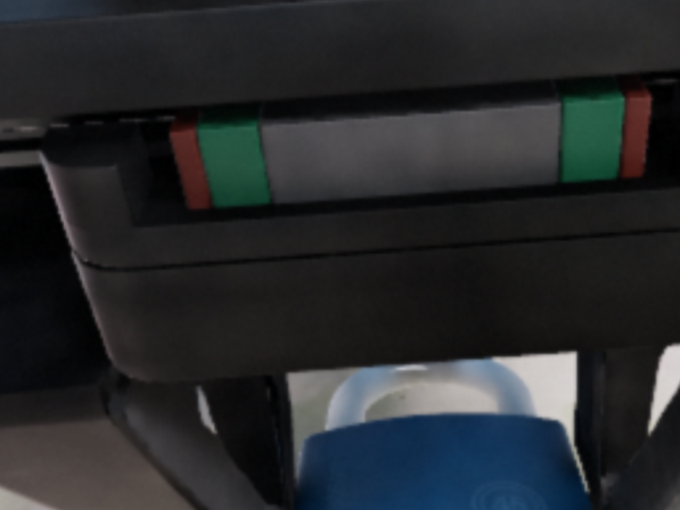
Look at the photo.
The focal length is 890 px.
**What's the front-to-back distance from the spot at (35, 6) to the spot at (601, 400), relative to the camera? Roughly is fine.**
about 3 inches

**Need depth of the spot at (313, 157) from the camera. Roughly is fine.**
about 2 inches

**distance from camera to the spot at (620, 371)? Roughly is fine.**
about 5 inches

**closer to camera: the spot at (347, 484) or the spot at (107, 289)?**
the spot at (107, 289)

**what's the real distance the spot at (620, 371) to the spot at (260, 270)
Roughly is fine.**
about 3 inches

